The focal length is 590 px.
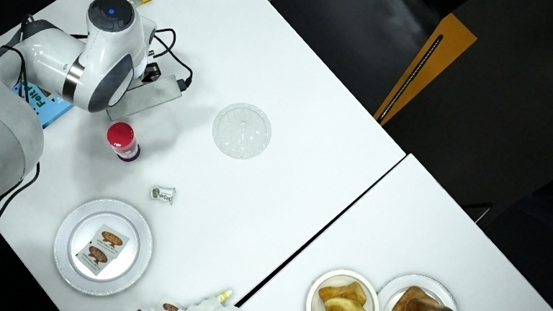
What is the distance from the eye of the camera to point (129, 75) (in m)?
0.96

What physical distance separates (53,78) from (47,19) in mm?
459

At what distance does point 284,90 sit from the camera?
4.307ft

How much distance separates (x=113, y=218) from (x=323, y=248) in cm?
43.3

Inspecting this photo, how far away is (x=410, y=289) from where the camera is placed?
1.21 metres

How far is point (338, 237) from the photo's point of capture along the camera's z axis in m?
1.24

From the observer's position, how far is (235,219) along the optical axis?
122.8 centimetres

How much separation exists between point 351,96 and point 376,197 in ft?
0.77

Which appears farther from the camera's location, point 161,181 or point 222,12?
point 222,12

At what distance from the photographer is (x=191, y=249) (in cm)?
120.3

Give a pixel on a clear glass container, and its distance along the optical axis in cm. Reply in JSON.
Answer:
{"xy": [241, 129], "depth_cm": 123.6}

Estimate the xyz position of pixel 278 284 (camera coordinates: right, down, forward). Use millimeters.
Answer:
(4, 262, 1203)

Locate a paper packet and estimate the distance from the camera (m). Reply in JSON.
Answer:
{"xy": [158, 194], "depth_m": 1.214}

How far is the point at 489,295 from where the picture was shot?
124.3 cm

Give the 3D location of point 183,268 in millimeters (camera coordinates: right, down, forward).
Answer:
(-187, 226, 1192)

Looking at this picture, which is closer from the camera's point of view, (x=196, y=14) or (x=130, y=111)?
(x=130, y=111)

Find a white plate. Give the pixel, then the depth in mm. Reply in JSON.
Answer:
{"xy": [134, 258], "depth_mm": 1185}

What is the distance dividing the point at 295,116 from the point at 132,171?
365 millimetres

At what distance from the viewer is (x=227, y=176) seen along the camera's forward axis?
1249 millimetres
